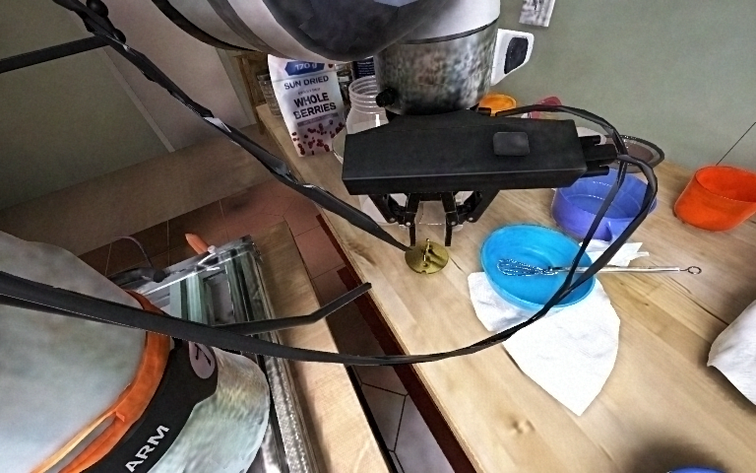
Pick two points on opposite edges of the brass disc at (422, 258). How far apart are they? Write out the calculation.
Real span ~ 5.7 cm
Opposite edges: (408, 266), (443, 248)
Span in pixels = sqrt((443 - 408)**2 + (266 - 248)**2) = 39 px
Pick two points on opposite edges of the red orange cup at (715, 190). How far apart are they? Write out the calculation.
Real span ~ 8.6 cm
Opposite edges: (715, 165), (715, 231)
Span in pixels = 231 - 165 = 66 px
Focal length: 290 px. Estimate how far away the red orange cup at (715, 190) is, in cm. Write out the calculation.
Distance from the camera = focal length * real span / span in pixels = 290 * 8.6 / 66 = 37.8 cm
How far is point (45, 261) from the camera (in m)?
0.130
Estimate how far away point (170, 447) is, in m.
0.192
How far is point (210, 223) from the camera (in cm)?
191.9
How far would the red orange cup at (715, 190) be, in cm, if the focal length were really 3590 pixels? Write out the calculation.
Distance from the camera = focal length * real span / span in pixels = 3590 * 8.6 / 66 = 467.8 cm
